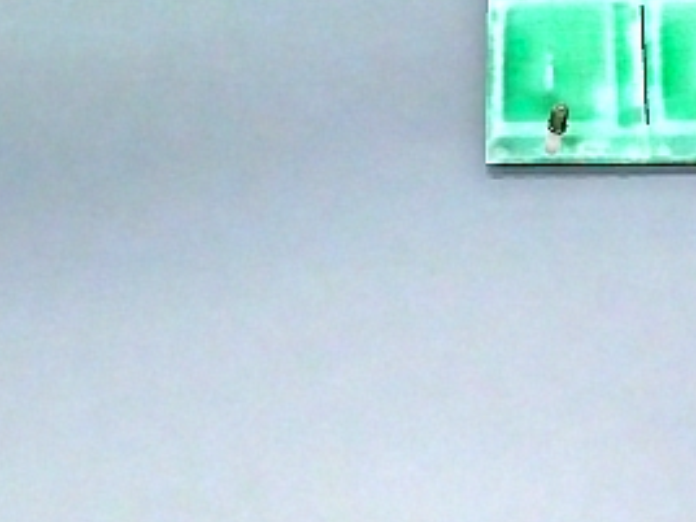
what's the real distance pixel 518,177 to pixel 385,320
approximately 6.1 cm
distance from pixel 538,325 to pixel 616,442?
approximately 4.2 cm
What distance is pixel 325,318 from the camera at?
approximately 57.6 cm
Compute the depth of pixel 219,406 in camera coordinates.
approximately 56.1 cm
